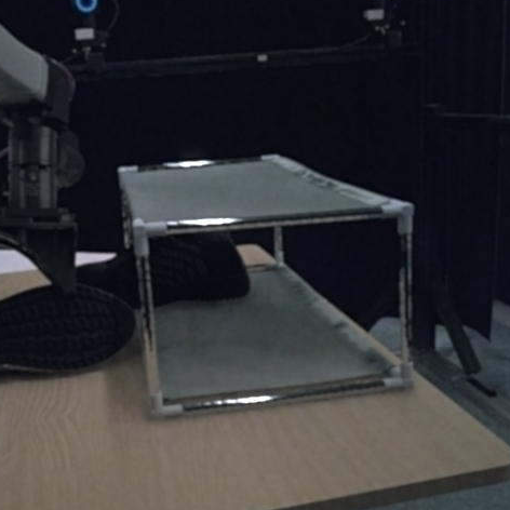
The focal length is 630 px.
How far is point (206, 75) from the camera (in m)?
2.058
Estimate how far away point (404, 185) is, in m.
2.265
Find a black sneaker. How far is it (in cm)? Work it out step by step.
Location: (52, 314)
Edge pixels: (19, 291), (28, 370)
Size in pixels = √((28 − 19)² + (370 − 291)²) = 80 px
True size ≈ 9.2 cm
Depth = focal length × true size ÷ size in pixels = 630 × 9.2 ÷ 80 = 72.5 cm
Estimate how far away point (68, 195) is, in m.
2.070
